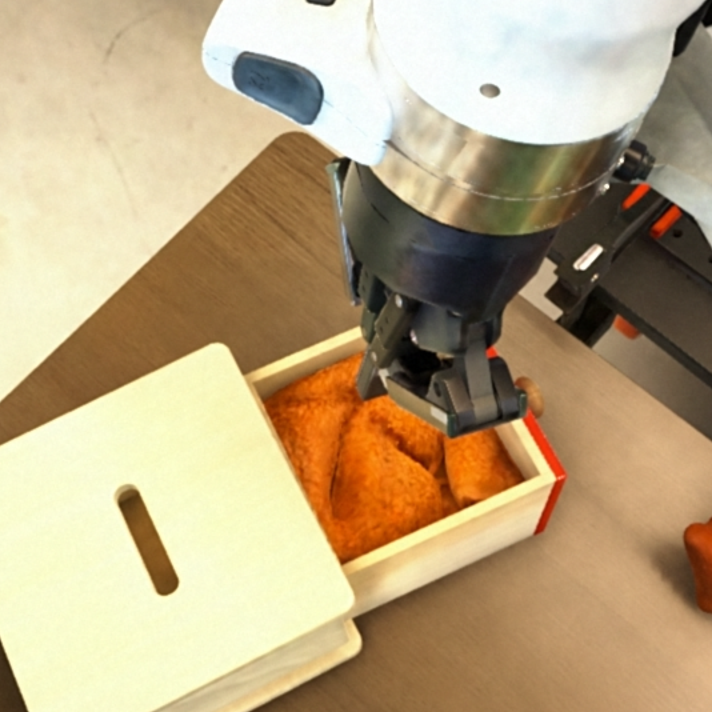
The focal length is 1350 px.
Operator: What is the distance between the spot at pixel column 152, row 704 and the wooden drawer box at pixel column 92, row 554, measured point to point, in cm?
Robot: Approximately 7.5 cm.
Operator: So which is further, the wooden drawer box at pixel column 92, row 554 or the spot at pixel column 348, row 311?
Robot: The spot at pixel column 348, row 311 is further away.
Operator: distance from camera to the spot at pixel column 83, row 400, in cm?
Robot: I'd estimate 77.2 cm.
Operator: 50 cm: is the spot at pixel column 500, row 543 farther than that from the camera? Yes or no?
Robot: Yes.
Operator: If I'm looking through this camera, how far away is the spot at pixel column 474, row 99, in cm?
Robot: Estimated at 36.2 cm.
